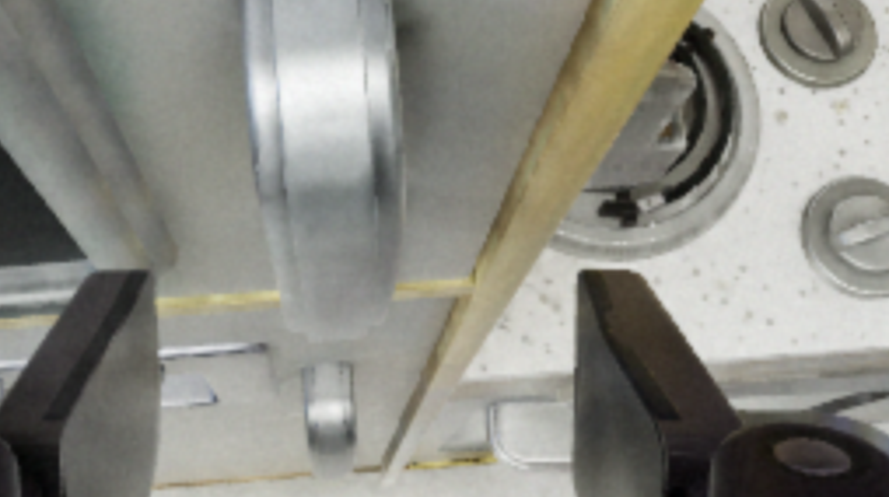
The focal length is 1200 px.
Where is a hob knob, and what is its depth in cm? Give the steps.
Position in the image: (852, 236)
Opposite edges: (869, 196), (869, 276)
Span in pixels = 276 - 196 = 80 px
Real span ~ 3.5 cm
Distance from the camera = focal length * real span / span in pixels = 1200 * 3.5 / 80 = 52.5 cm
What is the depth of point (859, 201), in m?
0.50
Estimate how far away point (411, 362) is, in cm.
46.5
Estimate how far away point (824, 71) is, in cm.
52.9
